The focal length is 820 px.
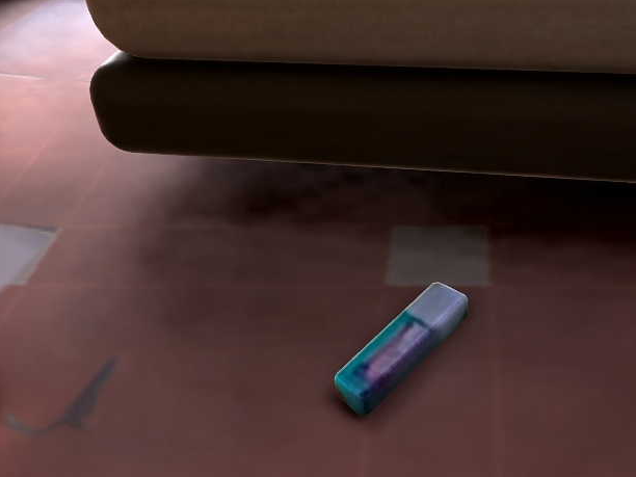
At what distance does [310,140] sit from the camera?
1.789ft

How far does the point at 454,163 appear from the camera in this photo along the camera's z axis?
0.526 meters

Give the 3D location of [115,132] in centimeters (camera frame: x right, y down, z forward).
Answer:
(-14.1, -7.4, 58.9)

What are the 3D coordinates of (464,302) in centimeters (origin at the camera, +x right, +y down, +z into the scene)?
(8.7, 3.8, 47.9)

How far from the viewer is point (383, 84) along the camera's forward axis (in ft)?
1.698

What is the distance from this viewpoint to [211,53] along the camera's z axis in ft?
1.797

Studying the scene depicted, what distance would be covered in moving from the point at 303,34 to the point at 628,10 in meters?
0.192

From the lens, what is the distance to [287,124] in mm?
543

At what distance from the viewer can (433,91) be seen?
1.665 ft

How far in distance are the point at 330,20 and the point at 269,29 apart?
1.62 inches

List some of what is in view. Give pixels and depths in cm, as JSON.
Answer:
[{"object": "teal rectangular bar", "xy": [382, 351], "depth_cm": 45.1}]

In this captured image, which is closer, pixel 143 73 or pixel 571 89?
pixel 571 89

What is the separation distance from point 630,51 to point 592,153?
64 mm

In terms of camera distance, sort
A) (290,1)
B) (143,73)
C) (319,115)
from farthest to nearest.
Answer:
(143,73)
(319,115)
(290,1)

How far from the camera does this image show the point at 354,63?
53.0 centimetres

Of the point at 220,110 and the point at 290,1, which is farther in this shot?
the point at 220,110

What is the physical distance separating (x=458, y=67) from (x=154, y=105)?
0.678 ft

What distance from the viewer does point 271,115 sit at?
543 millimetres
